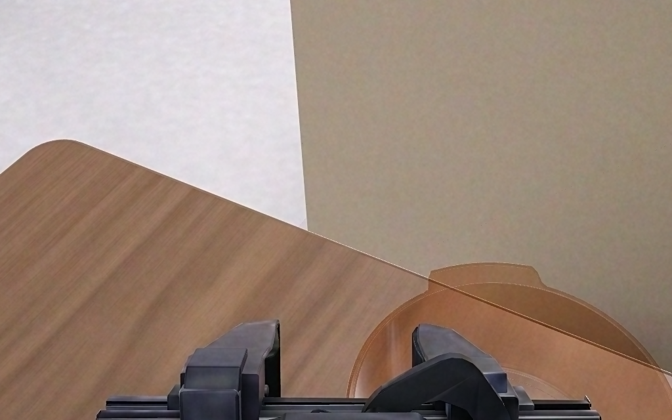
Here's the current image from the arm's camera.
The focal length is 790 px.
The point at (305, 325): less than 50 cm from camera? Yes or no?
Yes
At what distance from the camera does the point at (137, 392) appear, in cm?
25.3
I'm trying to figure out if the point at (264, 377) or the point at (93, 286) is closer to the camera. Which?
point at (264, 377)
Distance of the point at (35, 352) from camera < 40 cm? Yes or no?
Yes
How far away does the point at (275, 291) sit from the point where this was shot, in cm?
28.1
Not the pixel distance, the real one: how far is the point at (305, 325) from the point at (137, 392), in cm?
5.9
